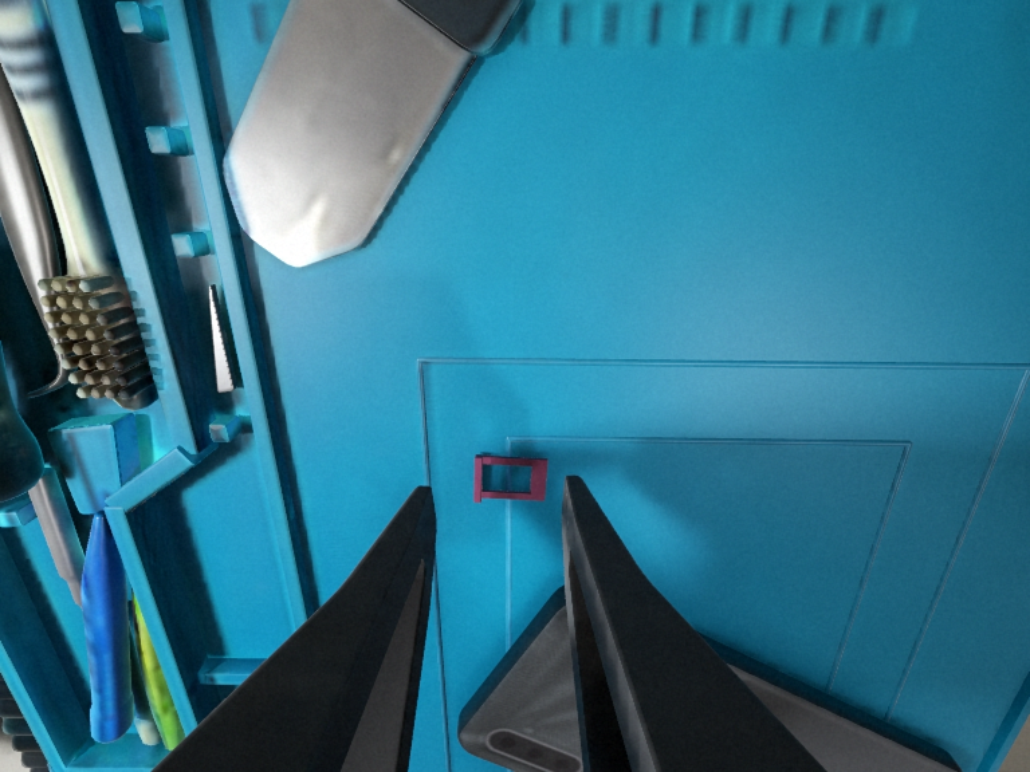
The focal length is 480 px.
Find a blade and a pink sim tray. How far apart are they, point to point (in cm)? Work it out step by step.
Blade: at (223, 353), depth ~ 11.3 cm
Pink sim tray: at (538, 463), depth ~ 12.3 cm
Difference across the image ~ 7.9 cm
Depth difference = 12.3 - 11.3 = 1.0 cm
Total distance = sqrt(difference across the image**2 + depth difference**2) = sqrt(7.9**2 + 1.0**2) = 8.0 cm
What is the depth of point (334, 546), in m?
0.14
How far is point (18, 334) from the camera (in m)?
0.12
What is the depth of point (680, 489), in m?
0.13
